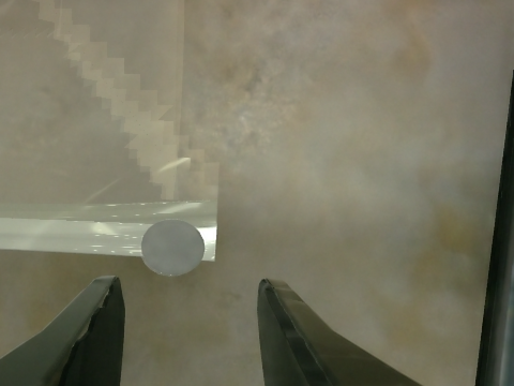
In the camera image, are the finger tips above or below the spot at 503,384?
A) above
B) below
A) above
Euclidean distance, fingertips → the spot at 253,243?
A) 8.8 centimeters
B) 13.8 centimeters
A) 8.8 centimeters
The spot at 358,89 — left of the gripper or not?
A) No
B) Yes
A) No
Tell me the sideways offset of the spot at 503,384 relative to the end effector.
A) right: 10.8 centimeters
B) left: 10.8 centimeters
A) right: 10.8 centimeters
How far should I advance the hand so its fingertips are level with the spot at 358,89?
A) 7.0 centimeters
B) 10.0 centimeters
B) 10.0 centimeters
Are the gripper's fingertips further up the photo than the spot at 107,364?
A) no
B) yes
B) yes
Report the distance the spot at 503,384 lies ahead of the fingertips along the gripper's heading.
1.5 centimeters
